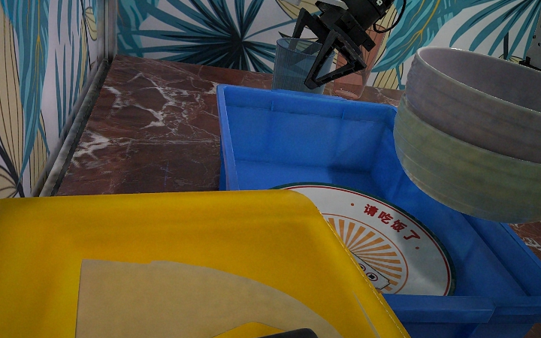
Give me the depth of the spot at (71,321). 140 mm.
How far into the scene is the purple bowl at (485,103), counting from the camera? 293 mm.
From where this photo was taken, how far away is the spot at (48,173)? 598 mm.
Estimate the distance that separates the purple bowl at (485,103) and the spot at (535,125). 31 mm.
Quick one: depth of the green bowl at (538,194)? 306 mm.
